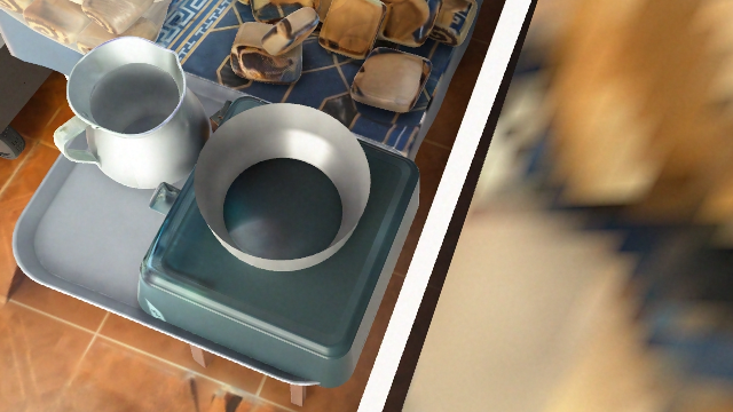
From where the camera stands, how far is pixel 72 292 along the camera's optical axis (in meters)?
0.923

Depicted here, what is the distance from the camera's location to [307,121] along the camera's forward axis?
89.1 cm

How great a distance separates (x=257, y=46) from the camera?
3.828 ft

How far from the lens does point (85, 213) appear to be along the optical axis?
3.259ft

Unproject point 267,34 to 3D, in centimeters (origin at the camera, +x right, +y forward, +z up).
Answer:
(-16.5, 115.6, 28.5)

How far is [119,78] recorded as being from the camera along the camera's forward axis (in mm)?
998

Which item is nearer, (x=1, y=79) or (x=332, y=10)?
(x=332, y=10)

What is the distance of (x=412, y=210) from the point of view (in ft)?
3.251

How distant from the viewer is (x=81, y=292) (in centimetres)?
93.1

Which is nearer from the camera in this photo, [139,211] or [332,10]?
[139,211]

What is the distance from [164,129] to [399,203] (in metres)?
0.327

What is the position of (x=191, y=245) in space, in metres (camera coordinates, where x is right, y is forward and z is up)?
(-0.219, 0.868, -0.049)

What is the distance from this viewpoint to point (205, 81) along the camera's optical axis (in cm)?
108.5

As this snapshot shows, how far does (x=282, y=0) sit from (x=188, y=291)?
0.611 metres

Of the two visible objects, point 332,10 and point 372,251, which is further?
point 332,10

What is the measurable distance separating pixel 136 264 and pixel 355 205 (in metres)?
0.327

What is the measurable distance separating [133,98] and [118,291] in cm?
30.0
